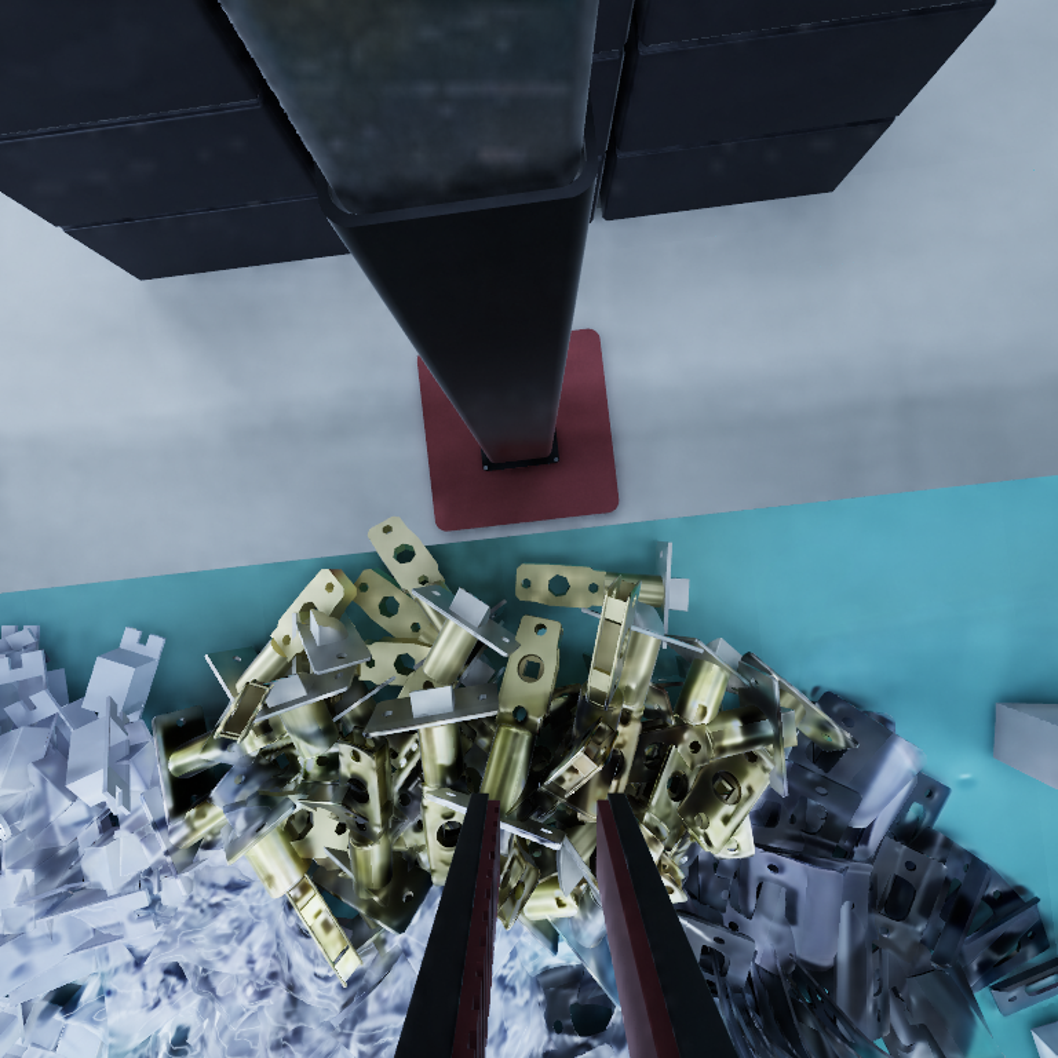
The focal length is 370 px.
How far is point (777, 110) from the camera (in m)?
0.745
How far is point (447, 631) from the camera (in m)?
0.185
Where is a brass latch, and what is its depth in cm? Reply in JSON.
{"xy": [419, 711], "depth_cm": 16.8}
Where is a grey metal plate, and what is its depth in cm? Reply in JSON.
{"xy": [740, 952], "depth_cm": 19.0}
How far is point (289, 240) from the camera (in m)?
0.920
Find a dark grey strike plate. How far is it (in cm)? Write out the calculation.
Position in the image: (942, 1006)
Edge pixels: (931, 1034), (971, 1007)
Apparent size = √((971 − 931)² + (1034 − 1007)²) = 48 px
Real size ≈ 2.7 cm
Distance = focal length × real size ÷ apparent size = 370 × 2.7 ÷ 48 = 20.8 cm
